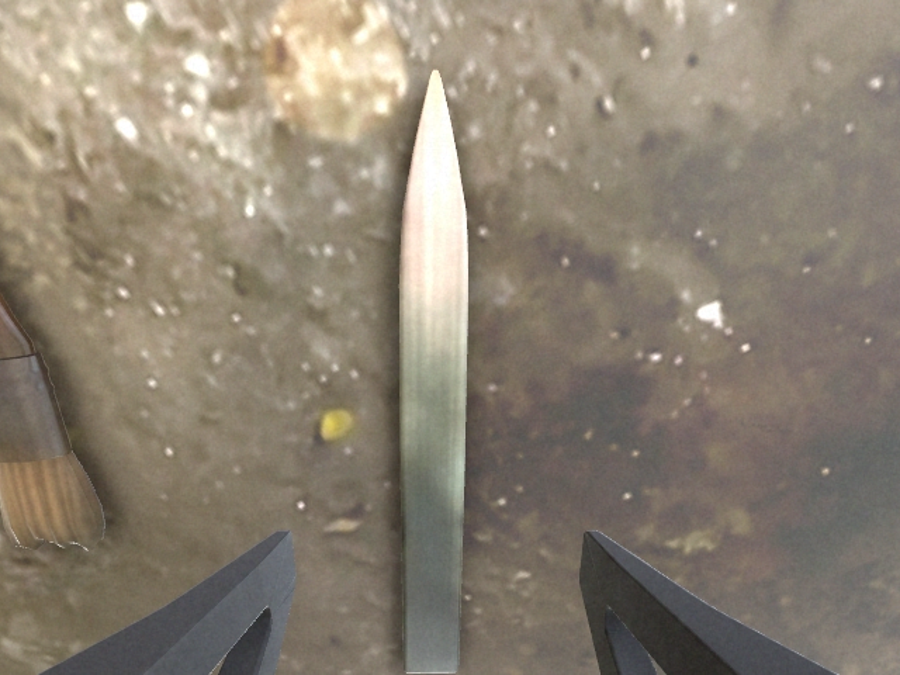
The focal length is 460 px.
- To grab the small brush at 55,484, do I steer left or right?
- left
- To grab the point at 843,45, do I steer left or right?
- right
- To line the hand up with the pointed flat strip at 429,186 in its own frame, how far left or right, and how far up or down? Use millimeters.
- left 2 mm, then up 78 mm
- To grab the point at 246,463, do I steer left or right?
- left
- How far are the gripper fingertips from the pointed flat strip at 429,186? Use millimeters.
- ~98 mm
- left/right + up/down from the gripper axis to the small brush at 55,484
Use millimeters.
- left 126 mm, then down 16 mm
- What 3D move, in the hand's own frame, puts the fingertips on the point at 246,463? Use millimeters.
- left 68 mm, then down 16 mm, then forward 61 mm
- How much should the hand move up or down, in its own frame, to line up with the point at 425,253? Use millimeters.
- up 59 mm
